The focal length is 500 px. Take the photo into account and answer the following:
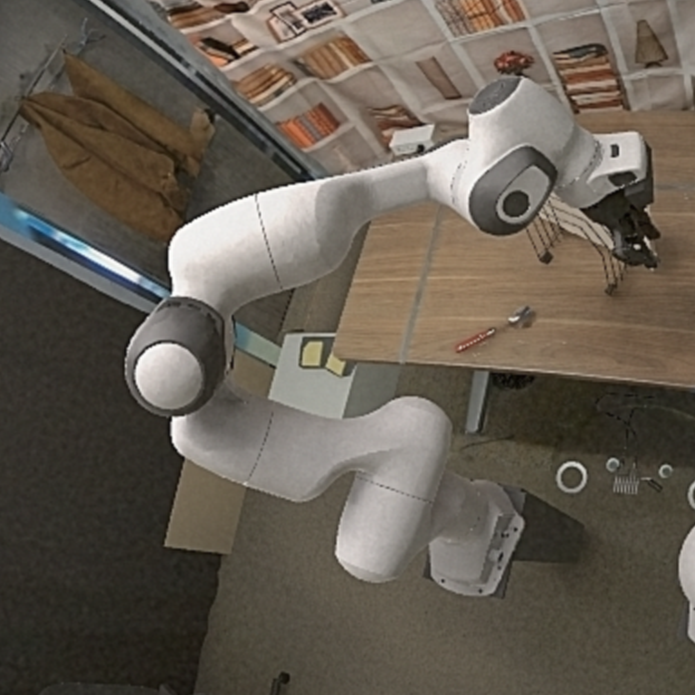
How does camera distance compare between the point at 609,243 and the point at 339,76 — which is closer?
the point at 609,243

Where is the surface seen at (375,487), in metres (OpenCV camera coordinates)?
(0.034, 0.173, 0.602)

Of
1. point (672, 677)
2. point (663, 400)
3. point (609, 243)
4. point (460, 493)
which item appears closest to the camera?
point (460, 493)

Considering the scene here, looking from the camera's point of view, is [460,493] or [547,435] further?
[547,435]

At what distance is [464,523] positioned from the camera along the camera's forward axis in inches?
28.17

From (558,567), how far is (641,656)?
1.443ft

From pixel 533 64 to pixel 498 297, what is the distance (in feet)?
1.97

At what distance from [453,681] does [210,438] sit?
157.7 cm

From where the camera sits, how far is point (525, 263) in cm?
105.7

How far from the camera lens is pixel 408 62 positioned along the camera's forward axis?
3.731ft

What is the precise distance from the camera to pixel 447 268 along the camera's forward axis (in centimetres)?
117.3

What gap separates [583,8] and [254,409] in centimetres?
105.8

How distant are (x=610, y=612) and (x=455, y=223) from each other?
1.32 meters

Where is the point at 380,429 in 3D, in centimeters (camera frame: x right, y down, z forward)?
(4.1, 10.1, 60.8)

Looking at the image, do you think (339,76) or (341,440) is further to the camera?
(339,76)

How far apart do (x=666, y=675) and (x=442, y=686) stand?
2.731ft

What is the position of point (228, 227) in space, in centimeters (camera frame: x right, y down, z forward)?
(-11.7, -12.1, 48.1)

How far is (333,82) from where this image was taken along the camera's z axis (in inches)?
49.15

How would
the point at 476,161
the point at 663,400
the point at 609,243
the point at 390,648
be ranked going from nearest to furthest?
the point at 476,161
the point at 609,243
the point at 663,400
the point at 390,648

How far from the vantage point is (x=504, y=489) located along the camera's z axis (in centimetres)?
87.7

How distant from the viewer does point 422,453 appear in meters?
0.61

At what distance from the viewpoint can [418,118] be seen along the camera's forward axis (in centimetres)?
133.9

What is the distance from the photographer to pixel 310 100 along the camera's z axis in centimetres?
134.0
